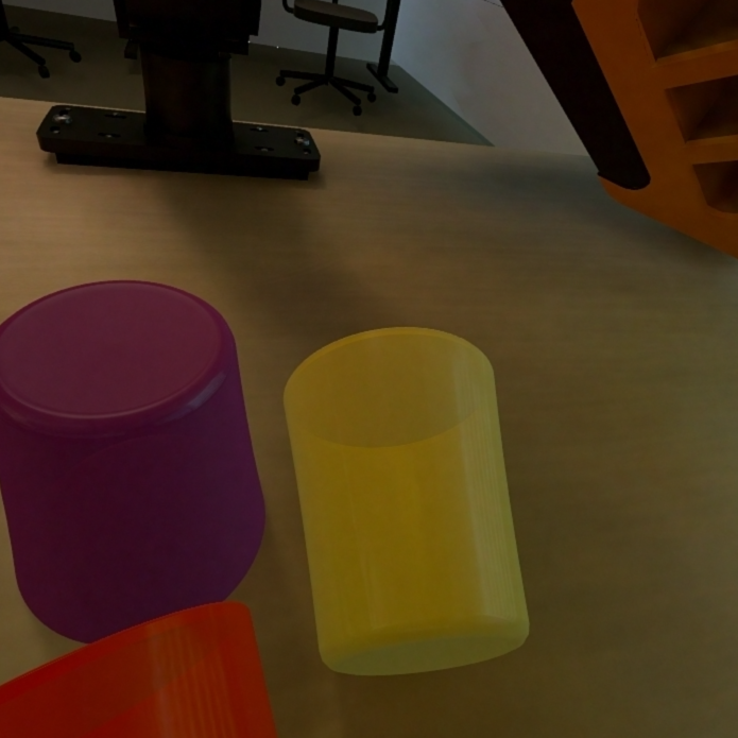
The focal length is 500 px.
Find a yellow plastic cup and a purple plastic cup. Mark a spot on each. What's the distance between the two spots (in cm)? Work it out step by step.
Yellow plastic cup: pixel (453, 568), depth ≈ 12.0 cm
Purple plastic cup: pixel (127, 430), depth ≈ 10.4 cm
Difference in the image plane ≈ 7.9 cm
Depth difference = 12.0 - 10.4 = 1.6 cm
Straight-line distance = √(difference in the image plane² + depth difference²) = √(7.9² + 1.6²) = 8.1 cm
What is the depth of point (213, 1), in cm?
30.2
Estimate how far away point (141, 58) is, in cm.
34.4
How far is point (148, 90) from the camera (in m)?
0.353
